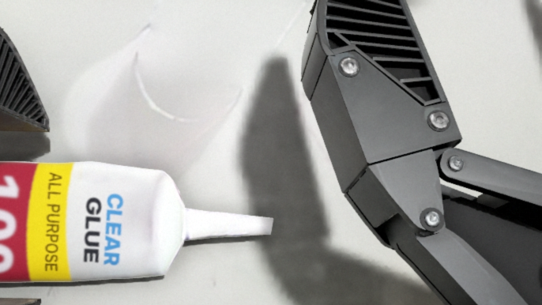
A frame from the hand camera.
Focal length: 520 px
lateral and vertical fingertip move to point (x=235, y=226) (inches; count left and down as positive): -3.1, +0.2
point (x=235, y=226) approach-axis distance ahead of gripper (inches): 0.4
